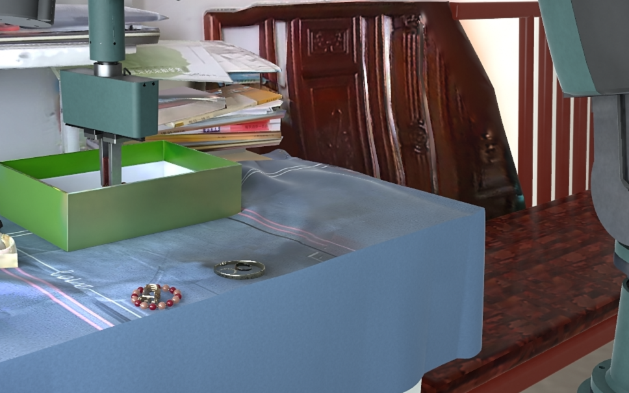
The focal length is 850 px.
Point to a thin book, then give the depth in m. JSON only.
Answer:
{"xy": [164, 130], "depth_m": 1.391}

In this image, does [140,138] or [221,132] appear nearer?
[140,138]

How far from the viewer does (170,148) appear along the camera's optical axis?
1357 mm

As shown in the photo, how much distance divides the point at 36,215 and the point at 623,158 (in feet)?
2.423

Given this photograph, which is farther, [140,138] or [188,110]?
[188,110]

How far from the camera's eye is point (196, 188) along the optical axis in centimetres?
118.3

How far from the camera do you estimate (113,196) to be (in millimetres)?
1093

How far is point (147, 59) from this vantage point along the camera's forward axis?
140.1cm

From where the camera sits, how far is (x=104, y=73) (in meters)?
1.126

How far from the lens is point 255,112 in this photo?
4.902 ft

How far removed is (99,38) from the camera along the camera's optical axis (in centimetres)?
111.0

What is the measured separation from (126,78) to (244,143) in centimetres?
41.7

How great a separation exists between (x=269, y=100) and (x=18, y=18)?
2.462 ft

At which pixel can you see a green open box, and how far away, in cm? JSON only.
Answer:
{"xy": [162, 201], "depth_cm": 114.8}

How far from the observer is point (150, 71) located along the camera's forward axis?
1353mm

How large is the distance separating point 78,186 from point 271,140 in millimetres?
398

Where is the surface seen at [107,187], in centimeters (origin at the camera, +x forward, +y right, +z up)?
(108.4, -26.4, 1.2)

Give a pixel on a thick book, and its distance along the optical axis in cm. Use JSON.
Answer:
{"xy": [178, 106], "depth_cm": 139.8}

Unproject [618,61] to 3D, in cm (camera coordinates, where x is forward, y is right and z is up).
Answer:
(70.7, 25.4, 11.3)

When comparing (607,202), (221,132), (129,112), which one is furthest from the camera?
(221,132)

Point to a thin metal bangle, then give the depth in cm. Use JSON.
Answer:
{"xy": [222, 274], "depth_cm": 99.1}
